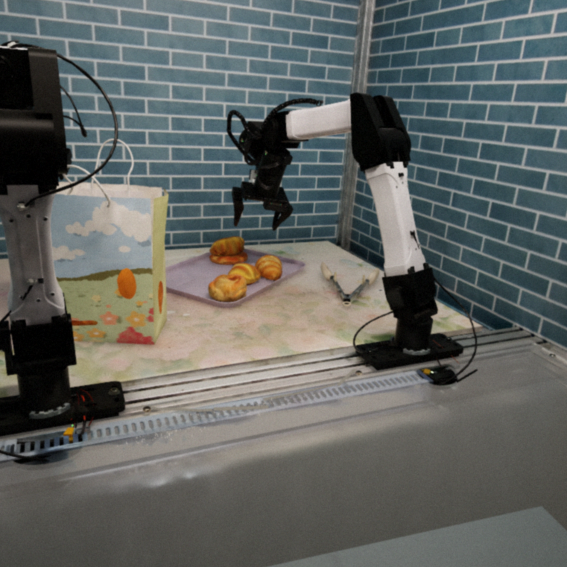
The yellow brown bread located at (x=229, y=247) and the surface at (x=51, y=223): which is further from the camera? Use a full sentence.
Out of the yellow brown bread located at (x=229, y=247) and the surface at (x=51, y=223), the one further from the camera is the yellow brown bread located at (x=229, y=247).
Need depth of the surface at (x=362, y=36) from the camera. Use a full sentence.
Looking through the camera, the surface at (x=362, y=36) is about 147.9 centimeters away.
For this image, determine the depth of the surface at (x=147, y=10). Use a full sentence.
The depth of the surface at (x=147, y=10) is 125.7 centimeters.
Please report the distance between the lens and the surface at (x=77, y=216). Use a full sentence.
From where the picture was taken, the surface at (x=77, y=216) is about 81.9 centimeters away.
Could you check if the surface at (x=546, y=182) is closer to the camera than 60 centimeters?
No
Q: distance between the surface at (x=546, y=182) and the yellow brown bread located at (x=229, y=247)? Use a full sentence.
As the crow flies, the surface at (x=546, y=182) to the yellow brown bread located at (x=229, y=247) is 75.9 centimeters.
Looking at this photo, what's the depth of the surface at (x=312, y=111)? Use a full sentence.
By my estimate, the surface at (x=312, y=111) is 96.4 centimeters from the camera.
